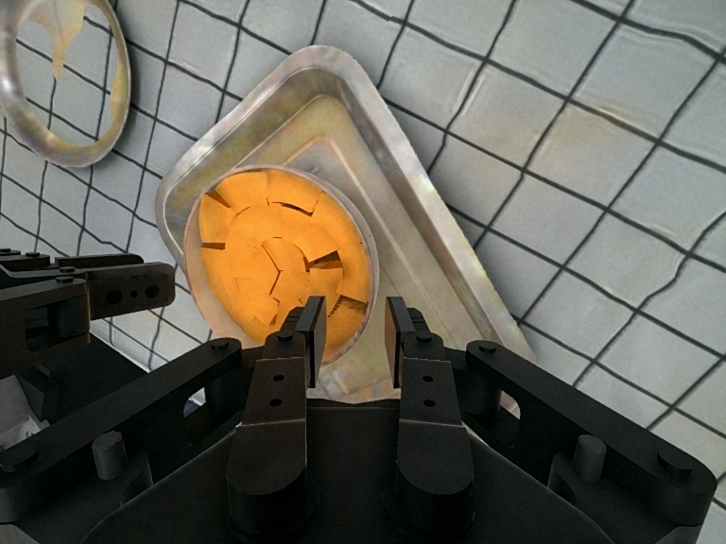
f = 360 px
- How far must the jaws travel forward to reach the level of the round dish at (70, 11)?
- Approx. 16.1 centimeters.
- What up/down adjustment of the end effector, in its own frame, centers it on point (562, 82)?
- It's 10.4 centimeters up in the gripper's frame.
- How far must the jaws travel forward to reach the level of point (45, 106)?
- Approx. 17.4 centimeters.
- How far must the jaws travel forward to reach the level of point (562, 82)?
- Approx. 6.1 centimeters.
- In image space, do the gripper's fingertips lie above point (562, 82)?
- No.
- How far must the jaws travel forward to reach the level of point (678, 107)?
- Approx. 4.6 centimeters.
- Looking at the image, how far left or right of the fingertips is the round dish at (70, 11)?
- Roughly 20.3 centimeters left.
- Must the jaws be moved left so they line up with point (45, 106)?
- Yes.
